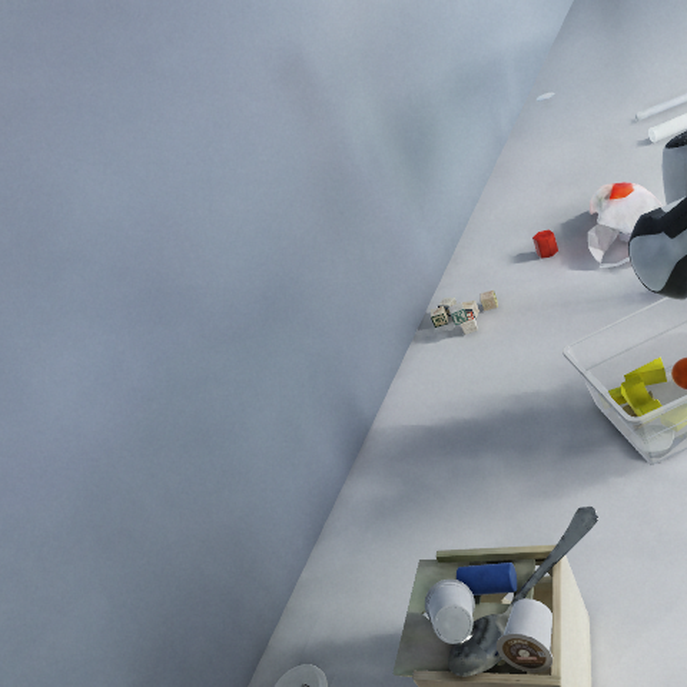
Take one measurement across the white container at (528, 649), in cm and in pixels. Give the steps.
True span ≈ 4.6 cm
Edge pixels: (500, 635), (551, 635)
Span in the image = 551 - 500 = 51 px
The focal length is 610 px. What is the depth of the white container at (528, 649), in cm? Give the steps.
Distance = focal length * true span / span in the image = 610 * 4.6 / 51 = 55.0 cm
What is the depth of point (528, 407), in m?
1.015
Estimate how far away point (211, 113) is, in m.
0.839
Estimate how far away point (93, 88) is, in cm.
67.9
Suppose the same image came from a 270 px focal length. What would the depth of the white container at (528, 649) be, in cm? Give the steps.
Distance = focal length * true span / span in the image = 270 * 4.6 / 51 = 24.4 cm
